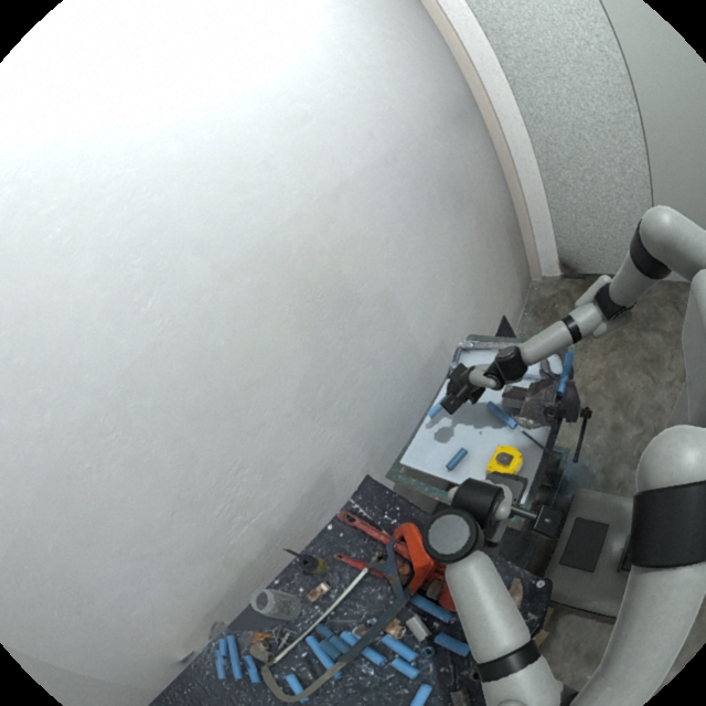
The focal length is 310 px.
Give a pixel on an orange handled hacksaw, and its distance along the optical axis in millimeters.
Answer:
(427, 563), 474 millimeters

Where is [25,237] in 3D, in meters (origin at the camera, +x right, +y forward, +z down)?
(-0.587, 0.316, -0.207)

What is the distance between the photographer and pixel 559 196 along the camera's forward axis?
5.617 ft

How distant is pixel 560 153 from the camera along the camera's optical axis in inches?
58.12

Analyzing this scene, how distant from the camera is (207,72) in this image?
1.588ft

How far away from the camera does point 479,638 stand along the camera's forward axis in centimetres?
19.2

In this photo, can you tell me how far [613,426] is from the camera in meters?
1.192

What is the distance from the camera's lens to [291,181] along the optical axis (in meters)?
0.706

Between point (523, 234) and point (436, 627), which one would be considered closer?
point (436, 627)

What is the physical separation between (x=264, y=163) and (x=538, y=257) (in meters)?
2.307

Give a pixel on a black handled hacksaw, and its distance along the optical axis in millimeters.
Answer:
(466,346), 1048 millimeters

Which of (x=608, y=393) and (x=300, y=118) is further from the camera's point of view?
(x=608, y=393)

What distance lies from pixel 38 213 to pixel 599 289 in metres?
1.112

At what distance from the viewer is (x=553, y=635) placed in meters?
0.702

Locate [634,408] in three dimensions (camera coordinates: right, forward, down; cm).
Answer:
(148.3, 116.9, 29.3)

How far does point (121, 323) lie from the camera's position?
1.585 feet

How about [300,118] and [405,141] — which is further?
[405,141]

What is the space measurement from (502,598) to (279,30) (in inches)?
51.63

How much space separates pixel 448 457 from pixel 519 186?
1.966m
